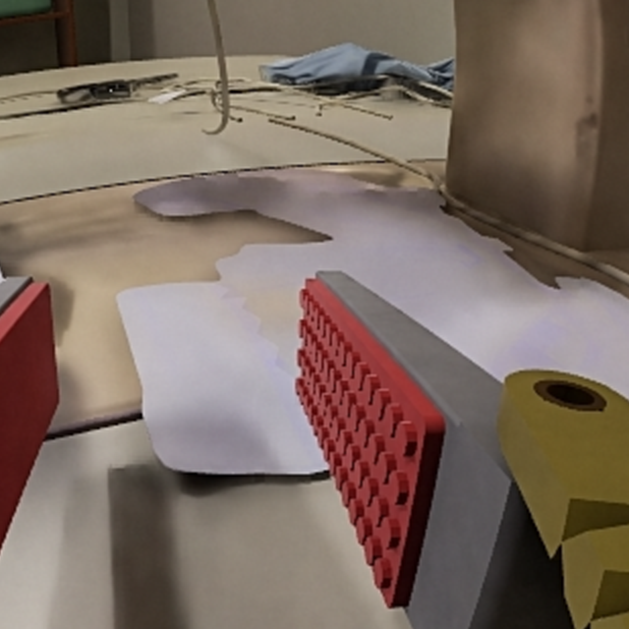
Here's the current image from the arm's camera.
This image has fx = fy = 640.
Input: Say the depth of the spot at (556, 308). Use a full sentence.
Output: The distance between the camera and the spot at (556, 308) comes out to 18.2 centimeters.
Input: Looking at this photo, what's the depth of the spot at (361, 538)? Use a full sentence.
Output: From the look of it, the spot at (361, 538) is 6.8 centimeters from the camera.
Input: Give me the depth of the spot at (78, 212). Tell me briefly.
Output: The spot at (78, 212) sits 24.9 centimeters from the camera.
